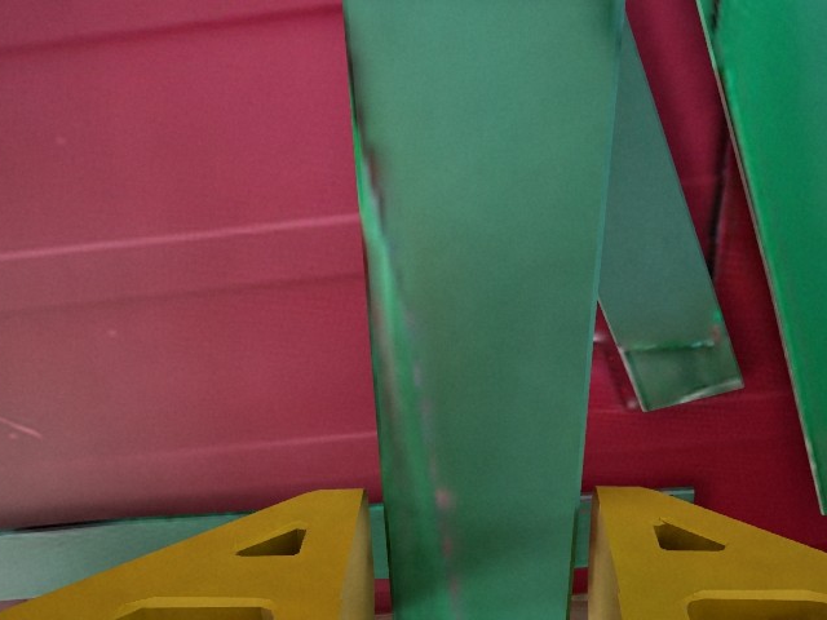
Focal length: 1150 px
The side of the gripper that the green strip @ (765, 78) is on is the right.
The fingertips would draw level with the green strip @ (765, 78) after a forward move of 6 centimetres.
